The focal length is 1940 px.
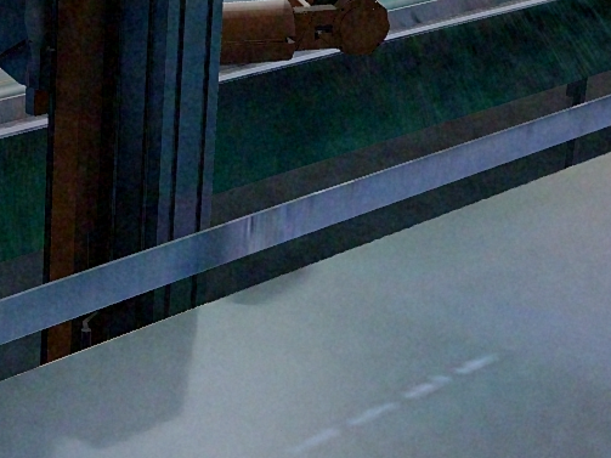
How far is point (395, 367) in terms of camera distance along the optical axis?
5.487 feet

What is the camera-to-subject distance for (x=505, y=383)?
5.443ft

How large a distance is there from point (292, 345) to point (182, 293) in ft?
0.789

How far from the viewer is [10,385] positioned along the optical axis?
1.575 metres

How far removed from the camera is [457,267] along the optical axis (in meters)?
1.918

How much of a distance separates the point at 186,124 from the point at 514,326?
14.29 inches

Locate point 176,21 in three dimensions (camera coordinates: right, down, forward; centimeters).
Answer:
(-12.0, -19.3, 179.6)

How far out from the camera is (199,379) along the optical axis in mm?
1616

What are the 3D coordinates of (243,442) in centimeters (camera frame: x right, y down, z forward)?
(-4.8, 16.6, 151.0)

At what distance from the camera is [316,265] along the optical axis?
74.56 inches

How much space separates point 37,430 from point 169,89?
1.419ft

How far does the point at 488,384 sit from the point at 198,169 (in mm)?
402

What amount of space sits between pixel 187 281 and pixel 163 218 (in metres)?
0.086

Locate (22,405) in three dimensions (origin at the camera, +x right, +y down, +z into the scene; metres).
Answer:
(-0.226, 0.141, 1.542)

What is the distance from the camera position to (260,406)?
1576mm

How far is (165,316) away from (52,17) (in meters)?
0.313

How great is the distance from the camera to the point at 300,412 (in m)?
1.571

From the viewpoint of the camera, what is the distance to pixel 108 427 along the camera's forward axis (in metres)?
1.517
